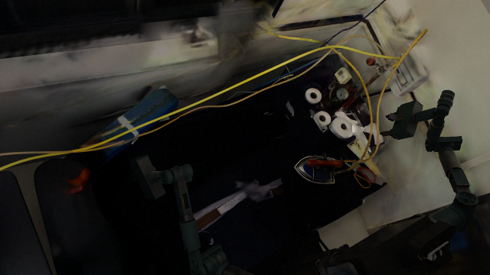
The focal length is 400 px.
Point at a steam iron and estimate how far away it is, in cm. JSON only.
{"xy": [316, 168], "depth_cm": 192.4}
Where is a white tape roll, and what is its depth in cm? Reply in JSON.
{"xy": [328, 120], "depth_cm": 211.3}
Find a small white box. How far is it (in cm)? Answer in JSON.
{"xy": [346, 75], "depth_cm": 201.7}
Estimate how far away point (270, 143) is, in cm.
194.0
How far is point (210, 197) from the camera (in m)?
1.77
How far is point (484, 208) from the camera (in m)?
2.03
